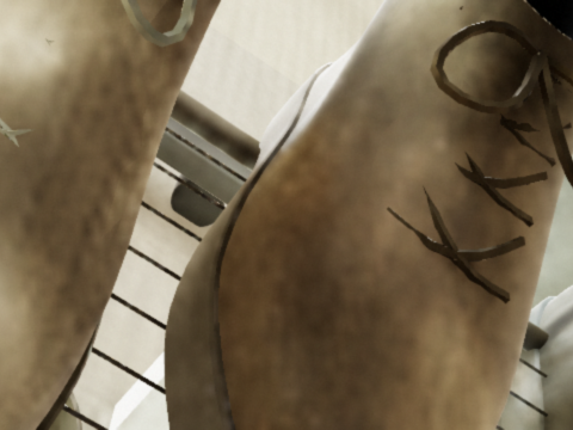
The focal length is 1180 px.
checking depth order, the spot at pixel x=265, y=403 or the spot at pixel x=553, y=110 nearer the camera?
spot at pixel x=265, y=403
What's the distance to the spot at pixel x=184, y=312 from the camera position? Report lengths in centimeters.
34.2
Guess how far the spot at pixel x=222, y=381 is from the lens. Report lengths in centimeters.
30.4
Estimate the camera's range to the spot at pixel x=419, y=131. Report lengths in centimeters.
34.9
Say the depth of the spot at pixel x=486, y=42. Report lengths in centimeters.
35.7
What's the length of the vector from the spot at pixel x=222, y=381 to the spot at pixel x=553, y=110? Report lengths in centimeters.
12.2
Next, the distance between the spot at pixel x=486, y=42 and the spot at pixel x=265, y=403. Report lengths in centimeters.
13.6
